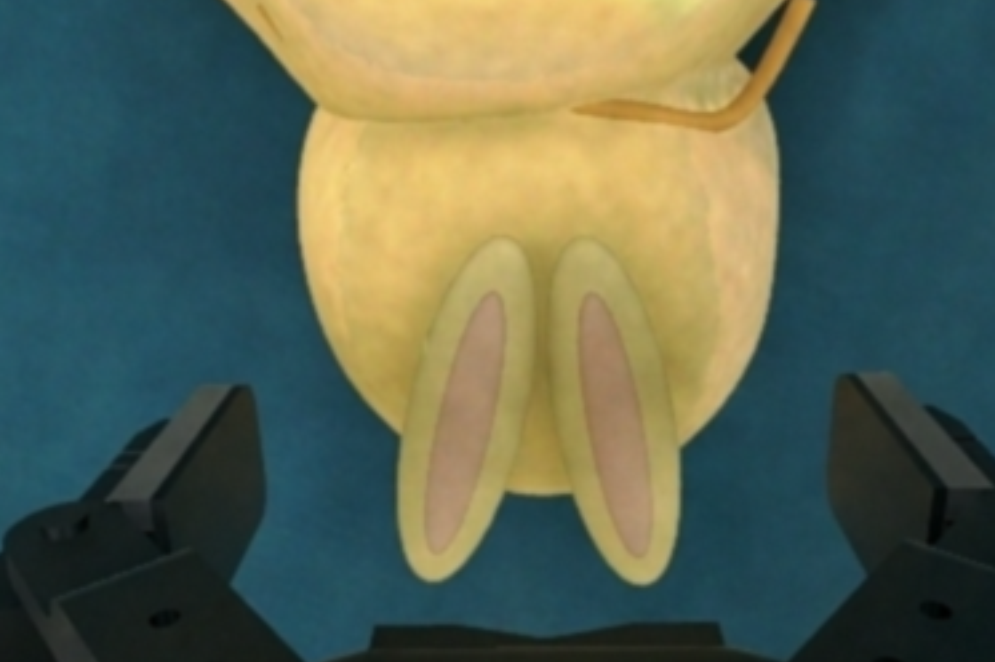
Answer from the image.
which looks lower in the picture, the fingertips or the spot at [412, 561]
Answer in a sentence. In the picture, the spot at [412, 561] appears lower than the fingertips.
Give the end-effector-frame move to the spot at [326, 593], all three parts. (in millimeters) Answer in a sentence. 56 mm to the left, 89 mm down and 83 mm forward to get there.
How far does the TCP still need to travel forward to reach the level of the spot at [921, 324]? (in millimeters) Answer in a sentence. That'd be 84 mm.
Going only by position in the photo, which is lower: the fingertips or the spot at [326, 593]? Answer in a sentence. The spot at [326, 593] is lower in the photo.
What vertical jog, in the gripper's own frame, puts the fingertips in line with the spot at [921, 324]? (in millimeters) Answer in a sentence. The up/down move of the end effector in its own frame that lines it up with the spot at [921, 324] is 12 mm down.
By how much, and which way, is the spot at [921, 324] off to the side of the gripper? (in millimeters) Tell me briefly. Roughly 90 mm to the right.
